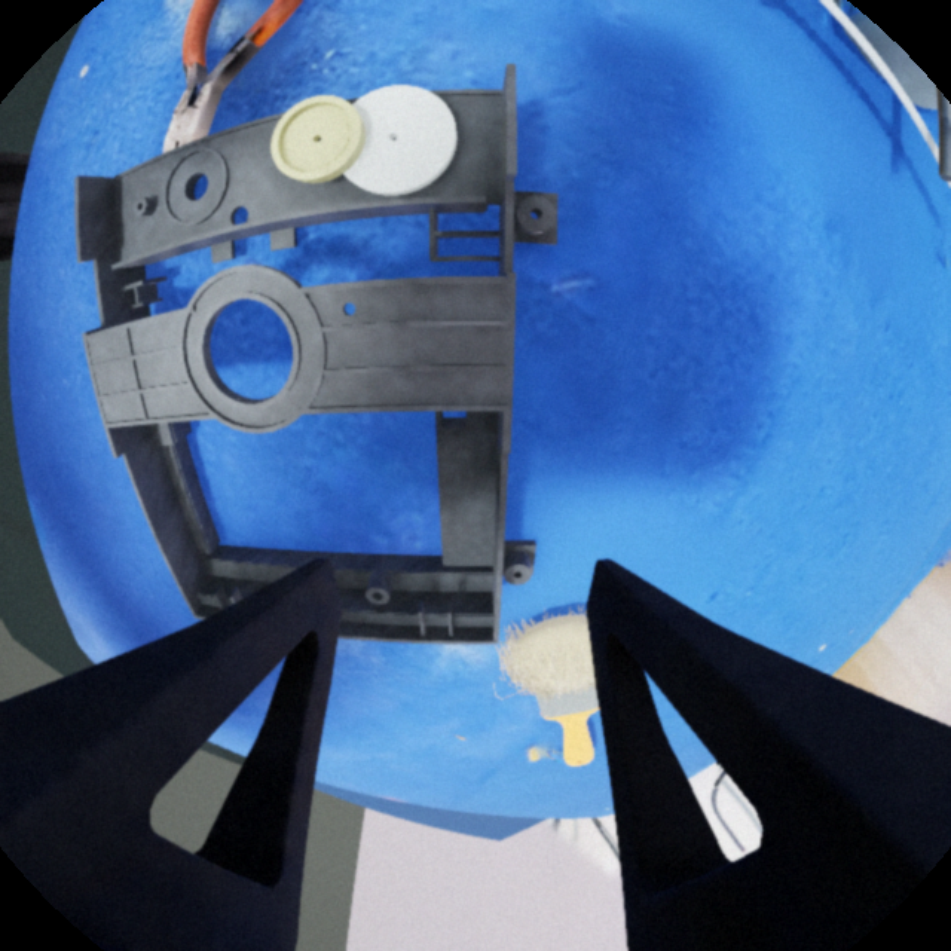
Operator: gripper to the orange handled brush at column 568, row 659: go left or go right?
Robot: right
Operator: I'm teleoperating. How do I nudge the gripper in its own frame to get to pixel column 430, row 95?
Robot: left 0.008 m / up 0.105 m / forward 0.039 m
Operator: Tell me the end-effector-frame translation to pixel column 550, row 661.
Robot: right 0.034 m / down 0.085 m / forward 0.045 m
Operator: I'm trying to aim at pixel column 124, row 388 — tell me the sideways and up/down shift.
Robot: left 0.100 m / up 0.039 m
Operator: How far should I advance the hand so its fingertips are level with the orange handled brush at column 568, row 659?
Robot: 0.044 m
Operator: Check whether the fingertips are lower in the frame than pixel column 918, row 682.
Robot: no
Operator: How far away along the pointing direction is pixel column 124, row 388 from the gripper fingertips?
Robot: 0.028 m
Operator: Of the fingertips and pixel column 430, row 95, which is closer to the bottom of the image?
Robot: the fingertips
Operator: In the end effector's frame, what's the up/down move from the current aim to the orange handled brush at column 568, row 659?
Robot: down 0.083 m
